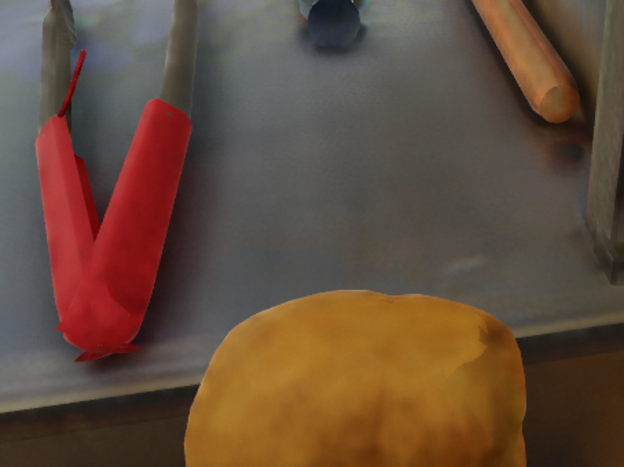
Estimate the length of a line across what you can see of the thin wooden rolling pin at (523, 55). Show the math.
Real size: about 2.0 cm
Opposite edges: (507, 65), (549, 41)
Size in the image = sqrt((549 - 507)^2 + (65 - 41)^2) = 48 px
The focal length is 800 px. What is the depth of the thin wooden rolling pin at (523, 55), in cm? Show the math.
Distance = focal length * real size / size in the image = 800 * 2.0 / 48 = 33.3 cm
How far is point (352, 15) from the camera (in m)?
0.378
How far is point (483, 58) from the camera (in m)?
0.373
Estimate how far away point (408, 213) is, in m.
0.282
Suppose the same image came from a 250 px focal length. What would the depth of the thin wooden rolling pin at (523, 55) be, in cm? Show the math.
Distance = focal length * real size / size in the image = 250 * 2.0 / 48 = 10.4 cm
